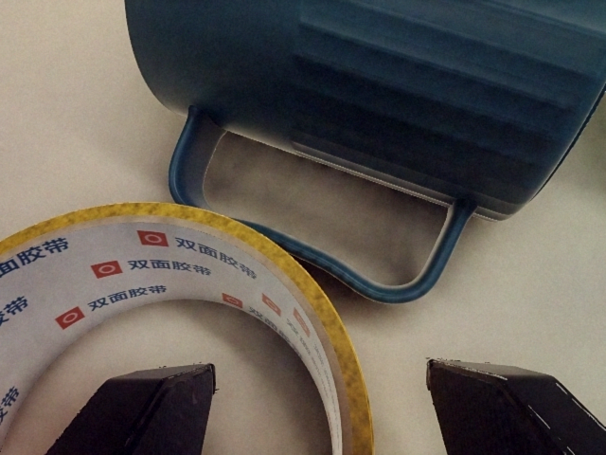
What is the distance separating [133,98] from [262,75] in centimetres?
8.4

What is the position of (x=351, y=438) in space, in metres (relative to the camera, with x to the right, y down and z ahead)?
(0.007, 0.032, 0.072)

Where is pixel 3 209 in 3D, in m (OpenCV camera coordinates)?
(-0.091, -0.006, 0.144)

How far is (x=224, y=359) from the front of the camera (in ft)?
0.390

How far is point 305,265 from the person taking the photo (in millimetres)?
132

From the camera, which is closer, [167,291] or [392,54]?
[392,54]

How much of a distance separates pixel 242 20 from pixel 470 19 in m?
0.044

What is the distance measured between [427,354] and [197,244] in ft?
0.209

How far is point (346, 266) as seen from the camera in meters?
0.113

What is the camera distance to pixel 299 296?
0.084 metres

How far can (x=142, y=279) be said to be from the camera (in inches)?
4.51

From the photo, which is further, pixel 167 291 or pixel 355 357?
pixel 167 291

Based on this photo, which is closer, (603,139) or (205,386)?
(205,386)

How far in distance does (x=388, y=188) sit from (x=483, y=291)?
0.041 meters

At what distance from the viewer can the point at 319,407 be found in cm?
11.3

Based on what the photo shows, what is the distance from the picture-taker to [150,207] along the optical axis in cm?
9.4

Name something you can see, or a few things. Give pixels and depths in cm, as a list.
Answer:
- yellow tape roll [204,260]: 10.3 cm

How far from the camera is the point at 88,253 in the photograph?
0.326ft
